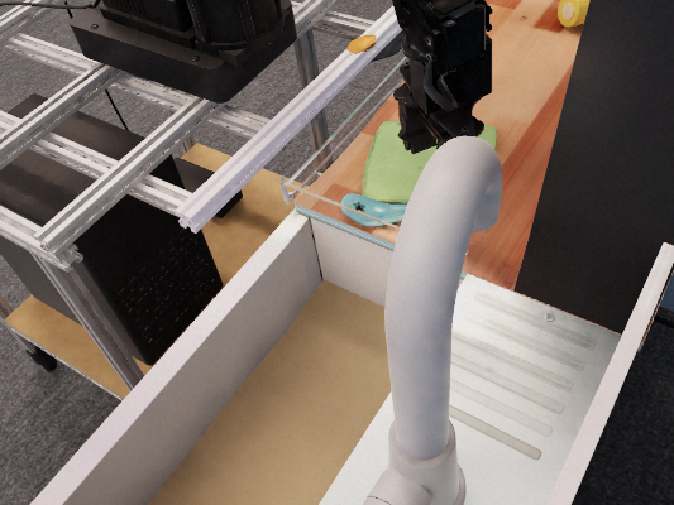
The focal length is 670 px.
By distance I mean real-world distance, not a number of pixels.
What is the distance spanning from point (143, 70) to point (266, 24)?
153 mm

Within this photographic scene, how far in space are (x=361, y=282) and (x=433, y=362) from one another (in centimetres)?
33.4

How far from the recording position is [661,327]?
104.0cm

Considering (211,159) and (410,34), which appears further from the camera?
(211,159)

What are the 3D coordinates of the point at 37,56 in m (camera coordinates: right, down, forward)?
(-0.372, -0.244, 0.831)

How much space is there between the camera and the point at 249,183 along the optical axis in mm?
1109

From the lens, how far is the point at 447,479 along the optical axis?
34.8 centimetres

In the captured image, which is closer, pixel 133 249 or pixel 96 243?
pixel 96 243

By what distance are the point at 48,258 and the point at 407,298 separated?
45.8 cm

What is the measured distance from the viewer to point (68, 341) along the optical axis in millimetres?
940

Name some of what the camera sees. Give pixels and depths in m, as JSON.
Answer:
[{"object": "tap spout", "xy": [445, 222], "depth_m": 0.239}]

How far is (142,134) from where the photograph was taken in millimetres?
1505

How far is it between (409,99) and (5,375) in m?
0.942

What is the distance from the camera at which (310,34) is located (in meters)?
0.836

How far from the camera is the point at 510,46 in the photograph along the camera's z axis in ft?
2.214

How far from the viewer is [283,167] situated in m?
1.381

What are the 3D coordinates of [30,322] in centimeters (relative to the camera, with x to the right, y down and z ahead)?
(-44.3, 10.2, 97.0)

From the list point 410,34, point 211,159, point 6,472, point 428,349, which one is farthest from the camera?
point 211,159
